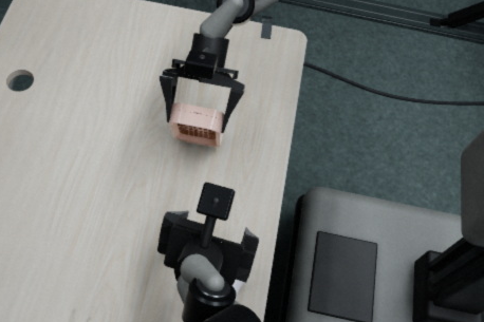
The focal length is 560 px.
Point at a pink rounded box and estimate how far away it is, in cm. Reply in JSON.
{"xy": [189, 130], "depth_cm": 97.8}
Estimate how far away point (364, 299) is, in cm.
129.6
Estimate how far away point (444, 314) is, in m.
1.211
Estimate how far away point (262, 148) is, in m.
1.001
